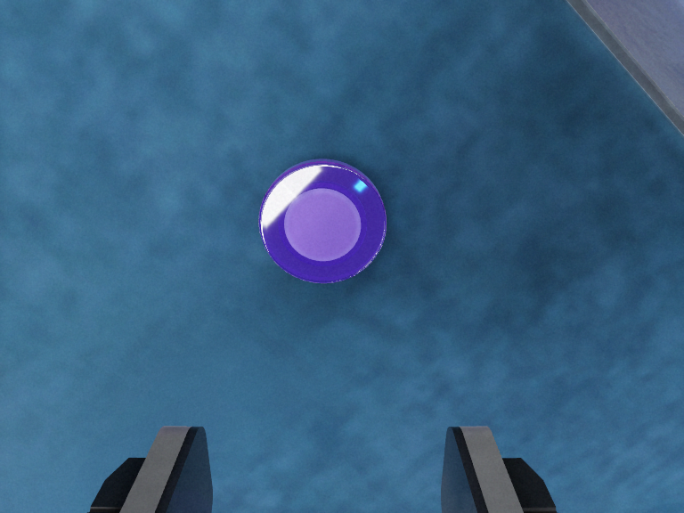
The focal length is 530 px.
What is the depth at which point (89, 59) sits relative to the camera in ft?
0.385

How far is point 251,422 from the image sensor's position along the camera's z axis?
15.4 cm

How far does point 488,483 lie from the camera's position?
8.1cm

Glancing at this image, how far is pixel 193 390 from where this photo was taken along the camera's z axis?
0.150 meters

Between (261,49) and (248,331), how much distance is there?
7.1 cm

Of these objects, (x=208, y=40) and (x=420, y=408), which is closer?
(x=208, y=40)

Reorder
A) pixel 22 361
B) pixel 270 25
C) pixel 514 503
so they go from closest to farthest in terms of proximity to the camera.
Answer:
pixel 514 503 → pixel 270 25 → pixel 22 361

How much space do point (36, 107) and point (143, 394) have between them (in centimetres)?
8.0

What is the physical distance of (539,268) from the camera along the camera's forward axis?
0.444 ft

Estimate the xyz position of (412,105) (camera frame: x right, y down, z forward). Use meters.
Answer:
(0.016, -0.034, 0.121)

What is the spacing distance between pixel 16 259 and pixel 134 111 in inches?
2.00

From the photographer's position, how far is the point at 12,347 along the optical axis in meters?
0.145

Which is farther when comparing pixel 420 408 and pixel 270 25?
pixel 420 408

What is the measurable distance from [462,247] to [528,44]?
0.048 metres

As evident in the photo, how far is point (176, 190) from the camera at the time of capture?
0.128 metres

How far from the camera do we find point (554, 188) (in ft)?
0.418

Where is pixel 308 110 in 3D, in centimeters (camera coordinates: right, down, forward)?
(-0.8, -3.3, 12.1)
